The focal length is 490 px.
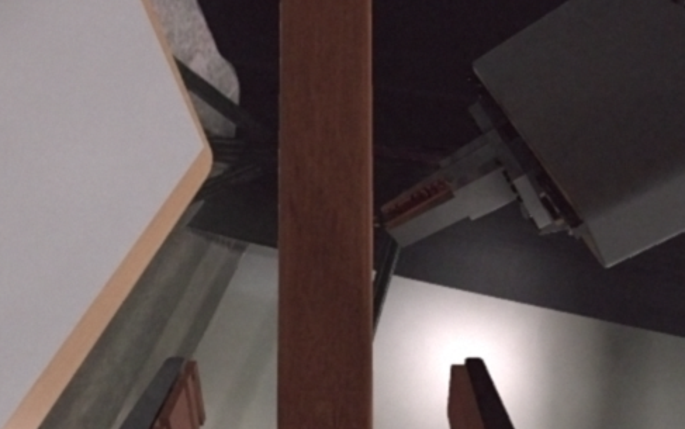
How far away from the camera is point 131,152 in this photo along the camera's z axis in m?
0.531

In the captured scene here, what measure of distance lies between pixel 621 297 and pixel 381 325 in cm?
77.2

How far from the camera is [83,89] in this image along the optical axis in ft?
1.502

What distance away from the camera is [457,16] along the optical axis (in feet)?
4.172

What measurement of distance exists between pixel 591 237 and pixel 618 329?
5.625ft

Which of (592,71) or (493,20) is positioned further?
(493,20)

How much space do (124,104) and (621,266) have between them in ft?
4.688

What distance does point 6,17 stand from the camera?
0.380m

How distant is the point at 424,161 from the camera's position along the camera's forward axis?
1.494m

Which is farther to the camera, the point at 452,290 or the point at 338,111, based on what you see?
the point at 452,290

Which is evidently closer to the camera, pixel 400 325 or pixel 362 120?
pixel 362 120

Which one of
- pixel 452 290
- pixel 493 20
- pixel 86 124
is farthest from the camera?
pixel 452 290

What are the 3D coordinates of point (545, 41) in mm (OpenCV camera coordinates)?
(103, -88, 245)

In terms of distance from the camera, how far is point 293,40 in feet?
0.365

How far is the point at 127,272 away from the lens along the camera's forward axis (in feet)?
1.924

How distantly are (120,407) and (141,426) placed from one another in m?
1.673

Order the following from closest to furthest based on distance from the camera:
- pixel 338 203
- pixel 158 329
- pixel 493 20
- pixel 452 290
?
pixel 338 203 < pixel 493 20 < pixel 158 329 < pixel 452 290

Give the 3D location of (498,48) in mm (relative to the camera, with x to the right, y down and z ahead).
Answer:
(86, -91, 265)

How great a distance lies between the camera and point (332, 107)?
0.359 feet

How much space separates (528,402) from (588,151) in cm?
155.7

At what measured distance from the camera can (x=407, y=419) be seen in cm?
154.3

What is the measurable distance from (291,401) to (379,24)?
1386 millimetres

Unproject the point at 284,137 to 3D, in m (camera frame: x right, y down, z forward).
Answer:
(-0.013, -0.017, 0.110)
